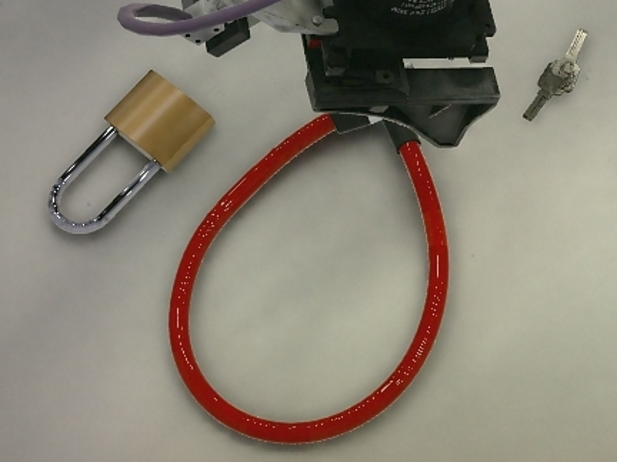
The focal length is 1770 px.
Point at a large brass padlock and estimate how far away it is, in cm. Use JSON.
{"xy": [160, 123], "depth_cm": 113.0}
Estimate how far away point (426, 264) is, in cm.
108.4
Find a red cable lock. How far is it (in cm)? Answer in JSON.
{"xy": [200, 388], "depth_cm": 105.8}
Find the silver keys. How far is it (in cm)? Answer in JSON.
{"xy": [566, 70], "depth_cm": 112.1}
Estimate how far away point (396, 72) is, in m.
0.922
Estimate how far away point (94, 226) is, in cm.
111.4
